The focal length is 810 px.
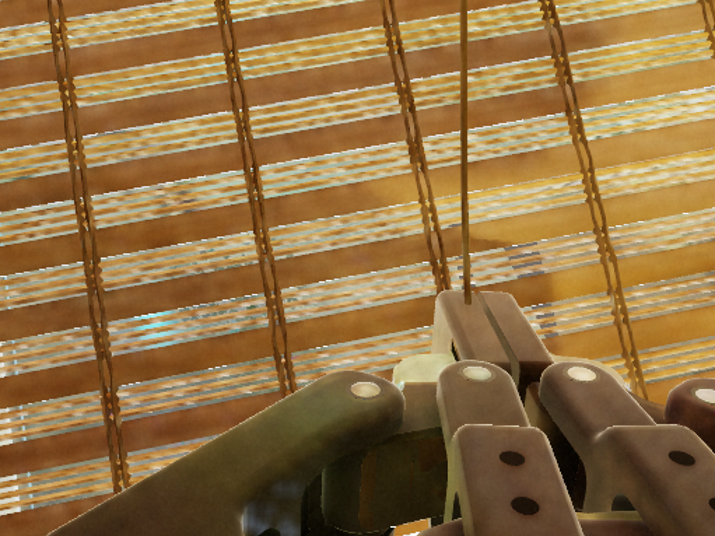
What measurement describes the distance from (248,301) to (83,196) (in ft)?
0.192

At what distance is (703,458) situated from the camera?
0.320 ft

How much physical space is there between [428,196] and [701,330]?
9.1 cm

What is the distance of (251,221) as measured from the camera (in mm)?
242

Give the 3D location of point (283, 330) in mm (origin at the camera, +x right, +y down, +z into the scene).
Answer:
(-22, 18, 236)

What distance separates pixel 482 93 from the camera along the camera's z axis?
25.1 centimetres

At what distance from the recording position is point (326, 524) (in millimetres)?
124

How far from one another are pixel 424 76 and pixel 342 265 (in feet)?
0.213

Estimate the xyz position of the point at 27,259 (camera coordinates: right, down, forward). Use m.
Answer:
(-0.097, -0.002, 0.237)

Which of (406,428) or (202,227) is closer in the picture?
(406,428)

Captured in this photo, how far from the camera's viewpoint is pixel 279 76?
249 millimetres

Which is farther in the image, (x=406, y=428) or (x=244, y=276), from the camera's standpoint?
(x=244, y=276)

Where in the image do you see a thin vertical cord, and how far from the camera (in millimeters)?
[462,153], 162 millimeters

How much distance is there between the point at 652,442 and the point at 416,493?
0.037 meters

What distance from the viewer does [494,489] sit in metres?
0.090

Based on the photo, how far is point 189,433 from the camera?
0.758ft

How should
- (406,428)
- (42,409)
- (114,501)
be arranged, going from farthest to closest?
1. (42,409)
2. (406,428)
3. (114,501)

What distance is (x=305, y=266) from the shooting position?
0.240 meters
